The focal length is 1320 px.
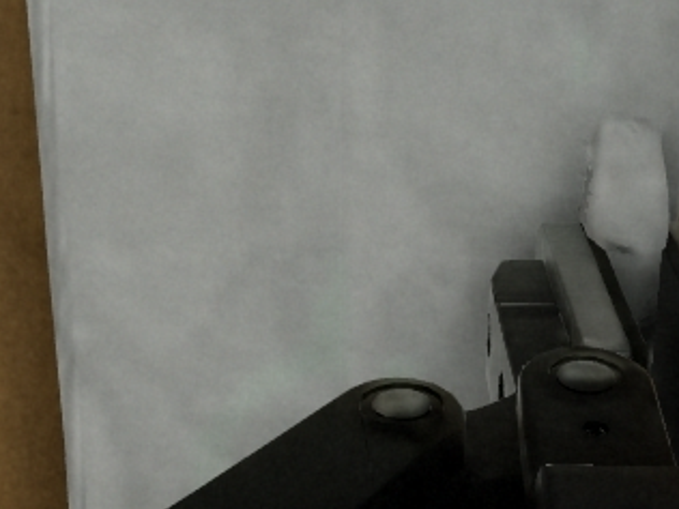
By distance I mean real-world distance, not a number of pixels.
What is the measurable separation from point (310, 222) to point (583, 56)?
0.143ft

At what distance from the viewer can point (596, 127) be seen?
160 mm

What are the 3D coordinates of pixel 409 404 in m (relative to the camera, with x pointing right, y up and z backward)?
(0.006, -0.013, -0.118)

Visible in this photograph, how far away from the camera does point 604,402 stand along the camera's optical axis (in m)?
0.119

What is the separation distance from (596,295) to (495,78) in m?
0.034

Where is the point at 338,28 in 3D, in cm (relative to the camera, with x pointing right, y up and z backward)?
(0.0, 2.9, -16.8)

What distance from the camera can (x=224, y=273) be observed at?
0.185m

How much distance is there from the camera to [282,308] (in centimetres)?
18.5

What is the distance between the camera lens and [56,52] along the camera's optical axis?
17.8 centimetres

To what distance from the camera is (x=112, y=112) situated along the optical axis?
17.9 cm

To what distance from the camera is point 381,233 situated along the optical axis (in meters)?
0.177

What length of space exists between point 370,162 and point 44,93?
0.047 metres

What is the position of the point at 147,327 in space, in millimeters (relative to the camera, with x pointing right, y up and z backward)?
(-28, -10, -191)

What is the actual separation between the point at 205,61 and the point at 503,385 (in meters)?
0.060

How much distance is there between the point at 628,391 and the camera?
0.397ft

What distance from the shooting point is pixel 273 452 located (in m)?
0.112
